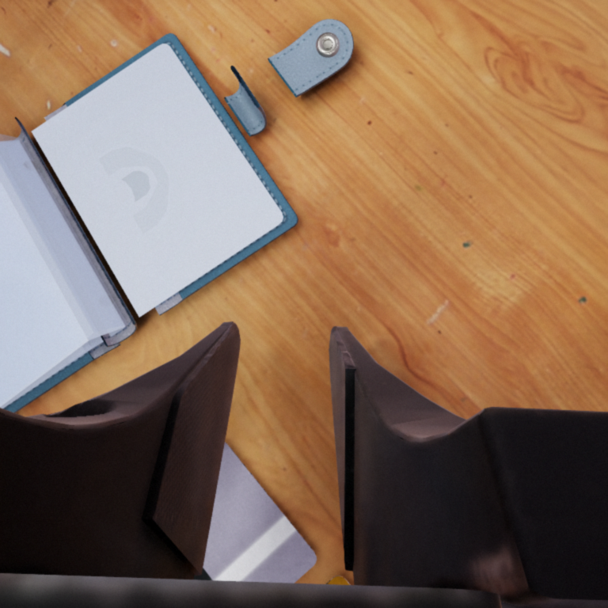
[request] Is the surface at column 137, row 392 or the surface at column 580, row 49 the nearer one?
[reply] surface at column 137, row 392
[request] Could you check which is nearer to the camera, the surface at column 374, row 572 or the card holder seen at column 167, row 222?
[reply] surface at column 374, row 572
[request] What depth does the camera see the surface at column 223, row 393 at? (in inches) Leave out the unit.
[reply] 5.1
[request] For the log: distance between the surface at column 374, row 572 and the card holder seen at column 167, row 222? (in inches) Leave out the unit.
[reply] 5.8
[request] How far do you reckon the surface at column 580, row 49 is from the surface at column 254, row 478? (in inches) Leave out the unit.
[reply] 8.3
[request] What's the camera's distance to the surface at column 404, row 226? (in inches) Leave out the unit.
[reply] 7.0
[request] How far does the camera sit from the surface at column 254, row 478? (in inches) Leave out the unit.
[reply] 6.8
